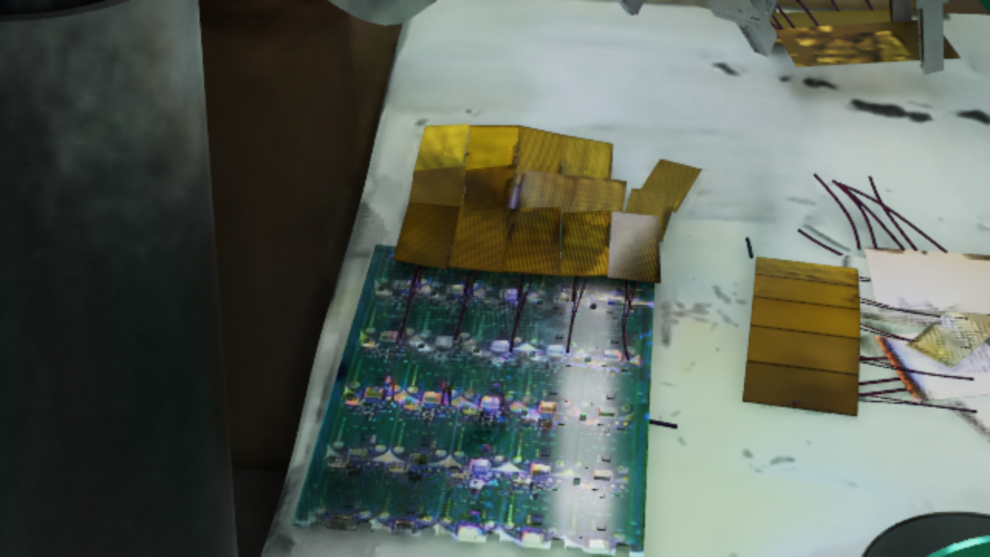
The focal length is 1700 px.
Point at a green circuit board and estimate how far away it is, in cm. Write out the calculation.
Position in the image: (419, 478)
Endpoints: (334, 385), (649, 414)
Size in pixels = sqrt((649 - 334)^2 + (414 - 385)^2) = 316 px
Physical size ≈ 14.2 cm
Distance from the camera = focal length * physical size / size in pixels = 1700 * 14.2 / 316 = 76.4 cm
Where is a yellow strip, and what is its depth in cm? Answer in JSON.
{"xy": [904, 45], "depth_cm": 101.7}
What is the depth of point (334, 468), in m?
0.714
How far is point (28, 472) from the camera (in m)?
0.880
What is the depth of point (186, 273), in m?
0.863
